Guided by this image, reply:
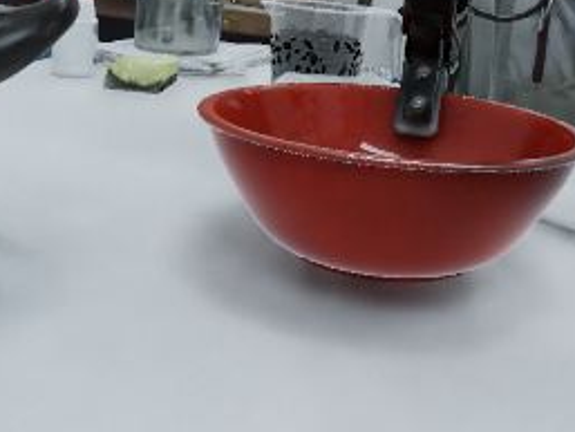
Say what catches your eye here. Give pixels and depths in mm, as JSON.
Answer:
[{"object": "clear measuring cup", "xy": [354, 25], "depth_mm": 563}, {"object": "red bowl", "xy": [285, 148], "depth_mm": 237}, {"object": "small steel pot", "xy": [162, 27], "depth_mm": 718}]

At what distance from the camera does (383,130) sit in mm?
373

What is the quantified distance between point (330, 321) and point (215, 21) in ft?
1.733

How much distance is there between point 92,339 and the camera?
250 mm

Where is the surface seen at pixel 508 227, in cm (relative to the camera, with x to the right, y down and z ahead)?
(7.9, 0.4, 25.7)

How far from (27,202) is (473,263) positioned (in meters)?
0.221

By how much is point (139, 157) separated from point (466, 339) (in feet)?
0.811

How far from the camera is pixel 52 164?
418mm

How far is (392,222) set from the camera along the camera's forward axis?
0.244 meters

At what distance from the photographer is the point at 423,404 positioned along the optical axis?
0.756 ft

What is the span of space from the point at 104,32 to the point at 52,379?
41.90 inches

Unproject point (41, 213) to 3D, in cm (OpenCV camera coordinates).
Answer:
(-12.0, 0.0, 34.9)

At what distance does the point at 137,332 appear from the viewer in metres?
0.257

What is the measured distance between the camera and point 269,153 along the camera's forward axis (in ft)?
0.812

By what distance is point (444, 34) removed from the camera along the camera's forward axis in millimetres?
339
